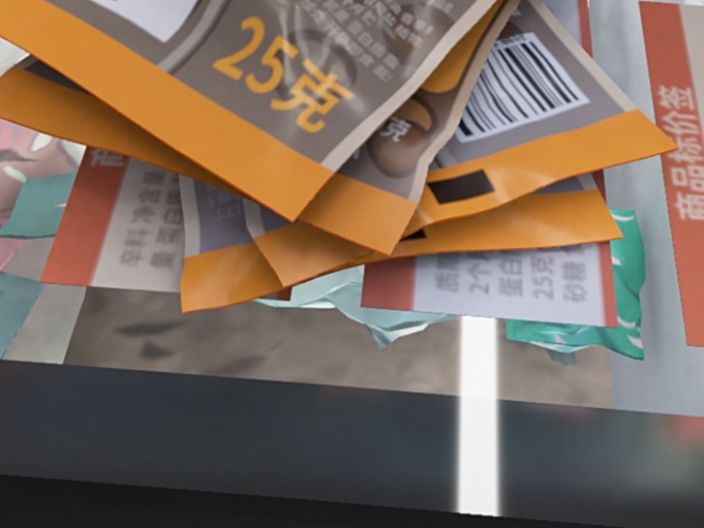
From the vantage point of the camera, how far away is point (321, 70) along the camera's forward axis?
15.4 cm

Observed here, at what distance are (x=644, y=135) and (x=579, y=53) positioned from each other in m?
0.021

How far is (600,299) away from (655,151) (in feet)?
0.089

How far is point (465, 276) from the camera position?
167 mm

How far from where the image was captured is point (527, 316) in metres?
0.163

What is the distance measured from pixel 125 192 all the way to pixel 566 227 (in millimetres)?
76

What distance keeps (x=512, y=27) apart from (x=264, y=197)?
7.1 centimetres

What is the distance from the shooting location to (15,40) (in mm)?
156

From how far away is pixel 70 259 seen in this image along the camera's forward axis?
169 mm

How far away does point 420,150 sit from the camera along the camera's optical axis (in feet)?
0.510

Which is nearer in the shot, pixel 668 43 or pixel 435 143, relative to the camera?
pixel 435 143

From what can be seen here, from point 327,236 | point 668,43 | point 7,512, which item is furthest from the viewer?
point 668,43

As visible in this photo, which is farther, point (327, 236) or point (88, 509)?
point (327, 236)

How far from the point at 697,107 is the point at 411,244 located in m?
0.069

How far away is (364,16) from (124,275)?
0.057m

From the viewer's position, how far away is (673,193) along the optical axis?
0.590 feet

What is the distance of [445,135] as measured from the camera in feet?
0.517

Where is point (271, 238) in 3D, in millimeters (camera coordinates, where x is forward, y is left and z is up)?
(154, 12, 4)

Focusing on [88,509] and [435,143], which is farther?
[435,143]

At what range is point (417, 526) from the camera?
133mm

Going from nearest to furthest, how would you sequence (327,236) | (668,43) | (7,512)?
(7,512)
(327,236)
(668,43)

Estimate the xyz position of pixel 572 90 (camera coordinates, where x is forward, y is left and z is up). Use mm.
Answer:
(178, -39, 30)

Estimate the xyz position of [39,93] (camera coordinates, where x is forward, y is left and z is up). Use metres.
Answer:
(0.166, 0.051, 0.028)
